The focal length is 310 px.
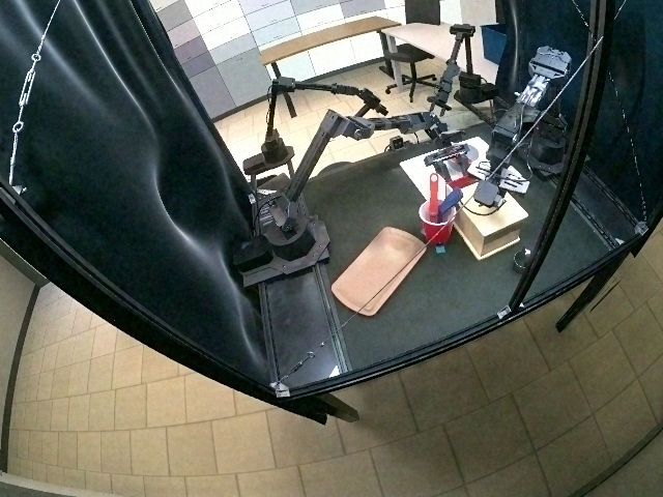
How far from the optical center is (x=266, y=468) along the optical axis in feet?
3.919

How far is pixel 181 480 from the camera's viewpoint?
120.1 cm

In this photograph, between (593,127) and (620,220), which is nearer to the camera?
(593,127)

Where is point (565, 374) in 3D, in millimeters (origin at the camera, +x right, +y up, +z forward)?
(1109, -597, 1074)

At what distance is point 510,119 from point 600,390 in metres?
1.384

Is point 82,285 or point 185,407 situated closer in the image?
point 82,285

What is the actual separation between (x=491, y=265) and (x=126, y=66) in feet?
3.288

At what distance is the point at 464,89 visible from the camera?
117.5 centimetres

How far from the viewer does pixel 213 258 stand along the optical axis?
717mm

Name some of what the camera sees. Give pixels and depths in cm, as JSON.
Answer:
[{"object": "red handled utensil", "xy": [433, 193], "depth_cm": 77.0}]

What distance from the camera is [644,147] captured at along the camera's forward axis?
1.704ft

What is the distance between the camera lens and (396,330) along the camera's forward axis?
0.710 metres

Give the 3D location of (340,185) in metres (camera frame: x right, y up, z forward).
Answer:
(0.031, 0.224, 1.081)

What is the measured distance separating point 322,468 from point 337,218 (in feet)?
3.646

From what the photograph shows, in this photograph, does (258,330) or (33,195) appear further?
(258,330)

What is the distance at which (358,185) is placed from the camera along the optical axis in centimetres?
105.5

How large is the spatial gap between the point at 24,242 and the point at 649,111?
1.263 meters

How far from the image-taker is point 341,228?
95.6cm
